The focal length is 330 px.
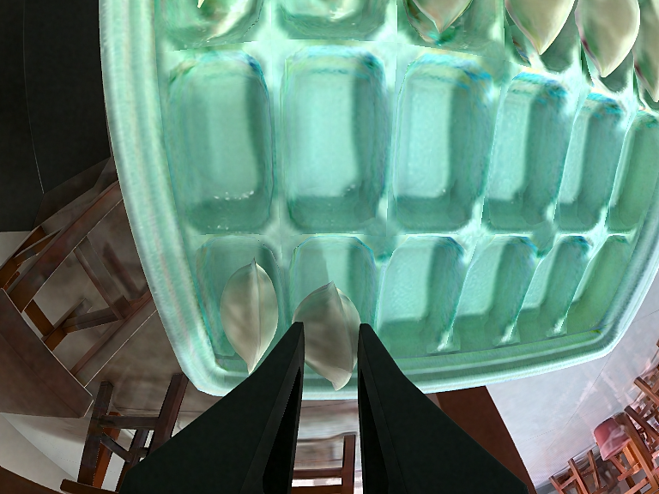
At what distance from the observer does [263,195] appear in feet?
0.379

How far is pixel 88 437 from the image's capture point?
0.730 metres

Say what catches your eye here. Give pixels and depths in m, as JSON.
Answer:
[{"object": "dumpling", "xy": [607, 36], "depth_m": 0.069}, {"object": "wooden stool", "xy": [30, 370], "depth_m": 0.277}]

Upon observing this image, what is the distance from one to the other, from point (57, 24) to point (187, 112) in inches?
20.18

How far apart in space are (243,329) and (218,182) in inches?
2.21

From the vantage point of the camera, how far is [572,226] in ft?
0.389

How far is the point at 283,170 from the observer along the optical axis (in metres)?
0.105

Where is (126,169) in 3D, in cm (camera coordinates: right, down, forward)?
(-5.9, -2.3, 8.1)

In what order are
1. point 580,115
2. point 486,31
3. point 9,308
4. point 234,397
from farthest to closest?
1. point 9,308
2. point 580,115
3. point 486,31
4. point 234,397

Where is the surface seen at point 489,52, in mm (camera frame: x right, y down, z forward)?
(50, -61, 82)

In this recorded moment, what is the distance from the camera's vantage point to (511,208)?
0.397 ft

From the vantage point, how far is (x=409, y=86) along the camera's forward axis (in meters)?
0.100

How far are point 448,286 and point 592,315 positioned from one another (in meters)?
0.107

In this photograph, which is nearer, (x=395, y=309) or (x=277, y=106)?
(x=277, y=106)

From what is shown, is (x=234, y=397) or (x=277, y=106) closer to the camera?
(x=234, y=397)

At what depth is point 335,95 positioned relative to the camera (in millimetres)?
102

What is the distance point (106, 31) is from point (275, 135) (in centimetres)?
6.1

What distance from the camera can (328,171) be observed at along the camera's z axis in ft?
0.377
